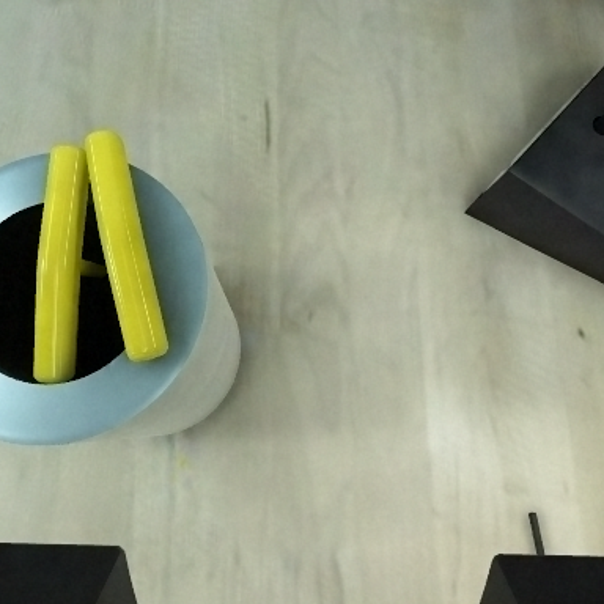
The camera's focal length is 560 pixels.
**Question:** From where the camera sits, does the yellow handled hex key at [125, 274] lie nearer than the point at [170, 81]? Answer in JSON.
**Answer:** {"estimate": true}

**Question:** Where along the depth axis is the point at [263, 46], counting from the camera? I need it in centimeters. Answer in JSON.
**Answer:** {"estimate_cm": 38.4}

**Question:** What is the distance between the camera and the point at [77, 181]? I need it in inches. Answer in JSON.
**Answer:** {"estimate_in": 7.1}

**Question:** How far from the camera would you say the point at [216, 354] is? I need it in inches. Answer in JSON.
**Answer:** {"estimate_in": 9.2}

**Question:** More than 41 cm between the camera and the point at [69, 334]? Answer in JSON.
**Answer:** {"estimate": false}

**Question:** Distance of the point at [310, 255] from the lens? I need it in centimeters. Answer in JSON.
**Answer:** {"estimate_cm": 35.3}

